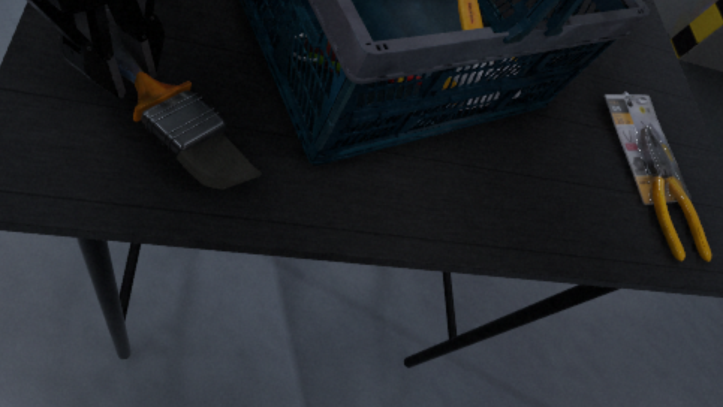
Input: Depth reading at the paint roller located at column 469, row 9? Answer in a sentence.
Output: It's roughly 499 mm from the lens.
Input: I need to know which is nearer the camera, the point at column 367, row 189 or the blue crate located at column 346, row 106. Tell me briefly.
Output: Should be the blue crate located at column 346, row 106.
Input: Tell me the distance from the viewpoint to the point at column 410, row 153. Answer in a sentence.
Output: The camera is 481 mm from the point at column 410, row 153.
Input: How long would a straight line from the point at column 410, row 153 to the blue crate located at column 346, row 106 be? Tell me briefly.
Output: Just about 122 mm.
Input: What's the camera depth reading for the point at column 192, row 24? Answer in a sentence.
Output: The point at column 192, row 24 sits about 461 mm away.
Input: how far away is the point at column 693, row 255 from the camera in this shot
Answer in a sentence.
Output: The point at column 693, row 255 sits about 549 mm away.
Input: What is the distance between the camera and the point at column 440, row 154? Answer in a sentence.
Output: It's roughly 492 mm from the lens.
